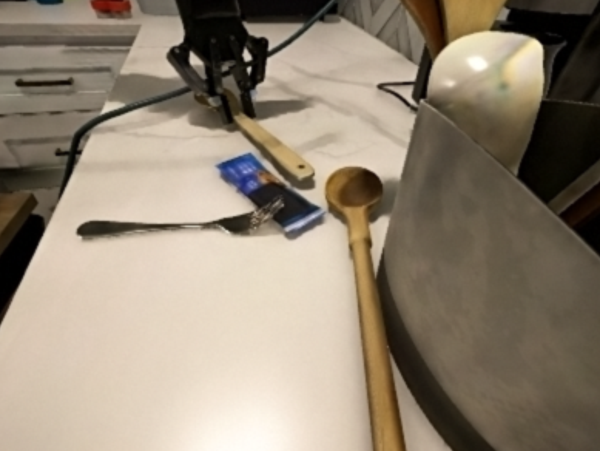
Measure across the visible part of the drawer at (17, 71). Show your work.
Actual span ≈ 19.1 cm
Edge pixels: (17, 46), (18, 112)
Span in the image = sqrt((18 - 17)^2 + (112 - 46)^2) = 66 px
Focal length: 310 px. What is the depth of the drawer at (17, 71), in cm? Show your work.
Distance from the camera = focal length * actual span / span in the image = 310 * 19.1 / 66 = 89.7 cm
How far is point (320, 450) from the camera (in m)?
0.17
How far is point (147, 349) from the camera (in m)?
0.21
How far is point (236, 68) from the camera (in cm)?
41.5
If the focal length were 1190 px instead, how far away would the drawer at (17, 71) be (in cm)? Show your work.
Distance from the camera = focal length * actual span / span in the image = 1190 * 19.1 / 66 = 344.4 cm
